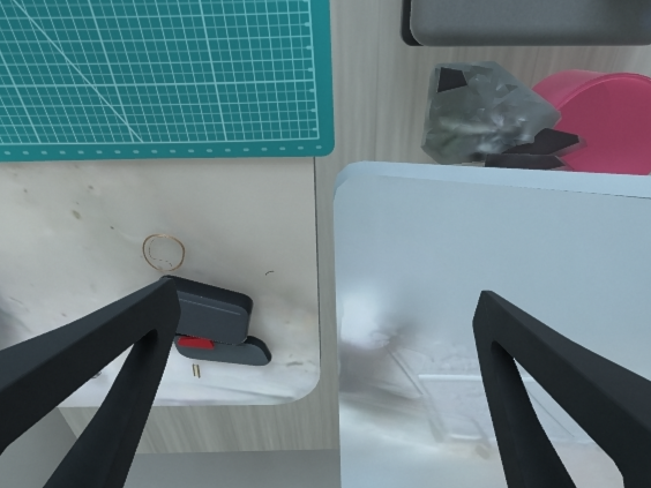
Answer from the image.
the surface at [188, 74] distance from lens	19.8 cm
farther object (the surface at [299, 25] | the surface at [113, 330])	the surface at [299, 25]
the surface at [299, 25]–the surface at [578, 357] distance	17.7 cm
